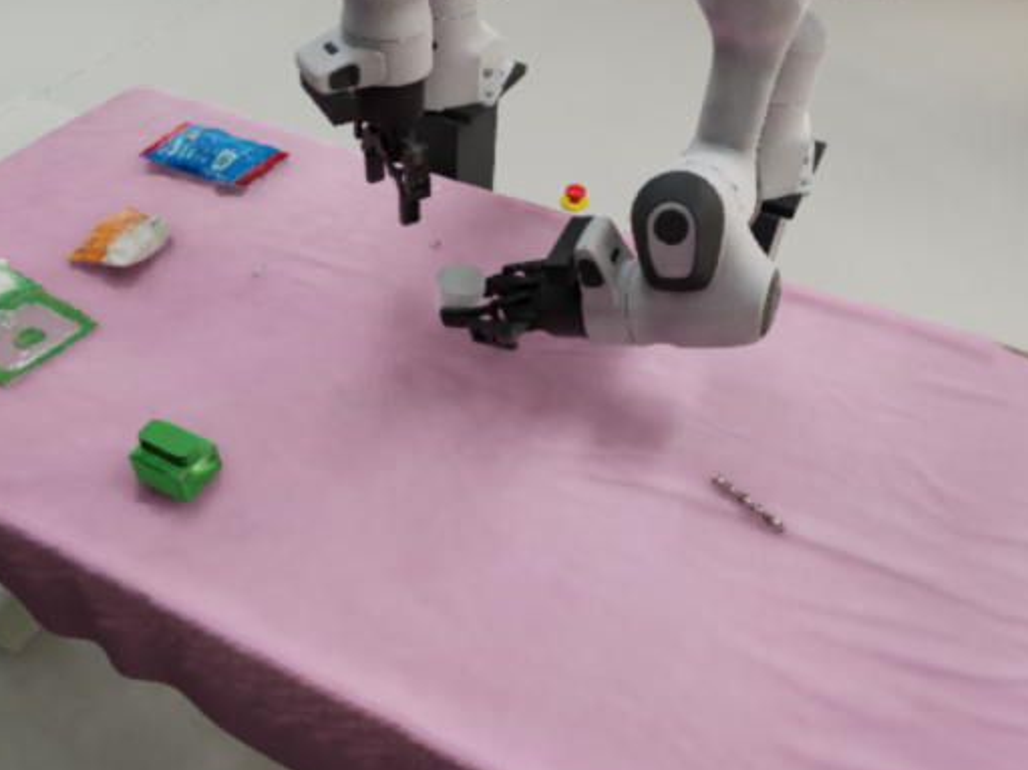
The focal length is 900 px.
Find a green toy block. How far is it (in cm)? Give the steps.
Position in the image: (178, 447)
Endpoints: (139, 442), (211, 478)
Span in pixels = √((211 - 139)² + (478 - 442)²) = 80 px
Real span ≈ 7.5 cm
Depth = focal length × real span / span in pixels = 900 × 7.5 / 80 = 84.4 cm
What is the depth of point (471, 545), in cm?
83.0
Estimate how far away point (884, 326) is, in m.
1.066
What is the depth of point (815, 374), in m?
1.005
